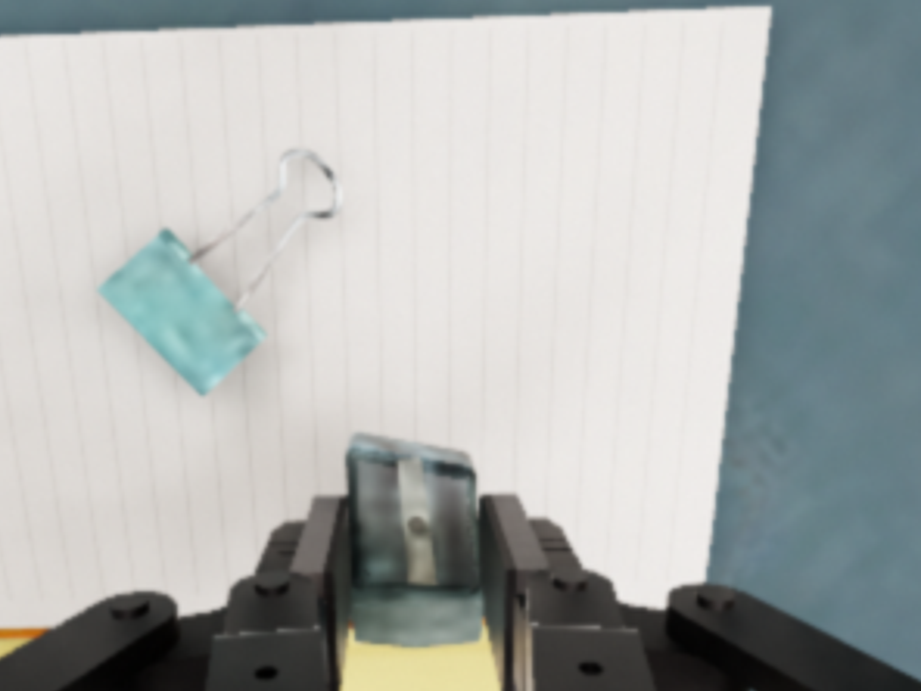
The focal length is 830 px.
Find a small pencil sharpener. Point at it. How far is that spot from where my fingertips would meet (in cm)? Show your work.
Where the fingertips would meet: pixel (416, 556), depth ≈ 15.5 cm
Small pencil sharpener: pixel (427, 490), depth ≈ 14.8 cm
Forward = object depth - fingertip depth = 14.8 - 15.5 = -0.7 cm
Right of the fingertips ≈ 0.2 cm
Down from the fingertips ≈ -1.2 cm
Straight-line distance = √(forward² + right² + down²) = √((-0.7)² + 0.2² + (-1.2)²) = 1.4 cm
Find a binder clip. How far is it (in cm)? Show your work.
Position in the image: (191, 322)
Edge pixels: (149, 343), (327, 165)
Apparent size = √((327 - 149)² + (343 - 165)²) = 252 px
True size ≈ 5.4 cm
Distance = focal length · true size / apparent size = 830 · 5.4 / 252 = 17.8 cm
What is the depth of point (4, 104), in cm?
17.8
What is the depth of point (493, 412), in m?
0.200
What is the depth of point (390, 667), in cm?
22.2
